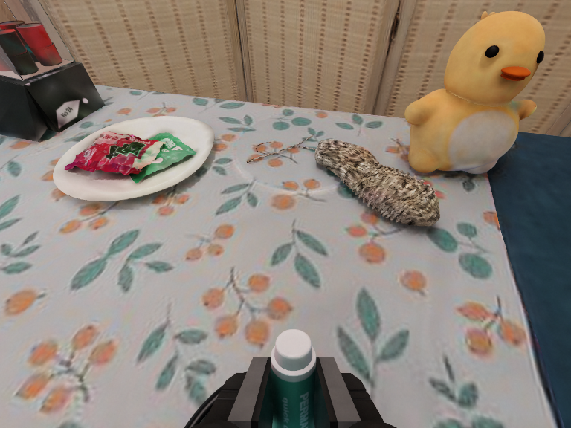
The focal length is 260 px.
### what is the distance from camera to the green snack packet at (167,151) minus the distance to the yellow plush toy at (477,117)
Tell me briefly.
About 8.1cm further away.

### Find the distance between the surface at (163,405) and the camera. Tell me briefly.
19.1cm from the camera.

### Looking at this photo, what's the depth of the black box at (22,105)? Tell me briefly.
Somewhere near 41.3cm.

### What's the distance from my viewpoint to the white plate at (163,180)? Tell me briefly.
The depth is 36.1cm.

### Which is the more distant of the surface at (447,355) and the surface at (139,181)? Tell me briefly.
The surface at (139,181) sits farther back.

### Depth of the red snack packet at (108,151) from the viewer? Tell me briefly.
Its depth is about 37.3cm.

